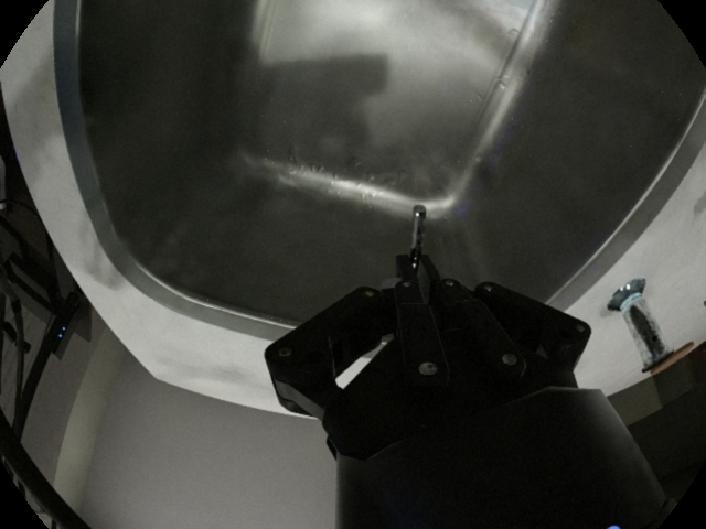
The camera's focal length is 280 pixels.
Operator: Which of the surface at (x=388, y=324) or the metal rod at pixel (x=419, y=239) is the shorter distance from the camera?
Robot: The surface at (x=388, y=324) sits closer.
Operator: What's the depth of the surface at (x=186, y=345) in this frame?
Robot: It's 28.4 centimetres away.
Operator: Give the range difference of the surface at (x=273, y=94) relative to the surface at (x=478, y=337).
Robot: Around 21.3 centimetres deeper.
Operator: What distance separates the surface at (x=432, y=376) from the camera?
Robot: Close to 6.8 centimetres.
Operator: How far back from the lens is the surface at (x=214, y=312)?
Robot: About 24.6 centimetres.
